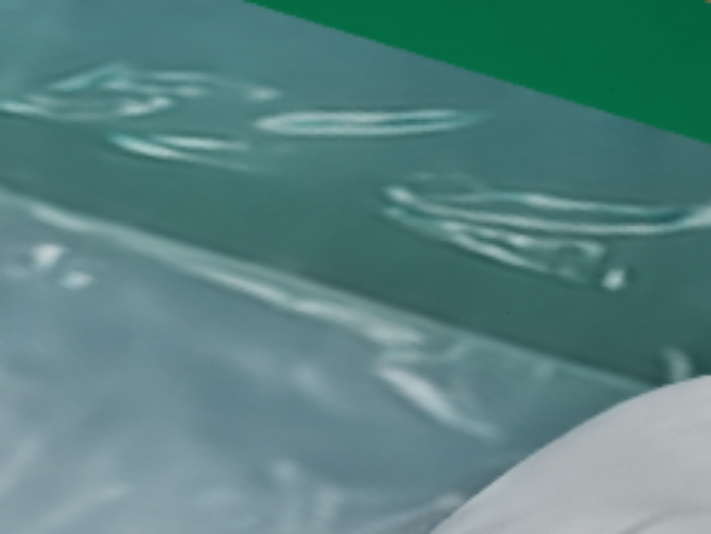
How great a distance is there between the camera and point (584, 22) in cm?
123.1

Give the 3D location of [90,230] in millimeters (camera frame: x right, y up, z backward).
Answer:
(-75, 10, -1866)

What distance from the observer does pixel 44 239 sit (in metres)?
1.86

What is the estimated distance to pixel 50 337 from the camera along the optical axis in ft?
6.04

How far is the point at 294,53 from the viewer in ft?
6.26

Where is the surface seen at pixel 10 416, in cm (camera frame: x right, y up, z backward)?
(-9.5, -4.1, -182.2)

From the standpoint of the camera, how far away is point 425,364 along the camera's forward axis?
72.04 inches

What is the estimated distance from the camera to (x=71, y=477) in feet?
5.93

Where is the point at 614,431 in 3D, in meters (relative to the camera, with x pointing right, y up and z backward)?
(0.070, -0.044, -1.775)

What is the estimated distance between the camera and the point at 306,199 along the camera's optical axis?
73.67 inches

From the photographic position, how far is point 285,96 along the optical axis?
1.90 m

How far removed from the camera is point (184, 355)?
6.019 ft
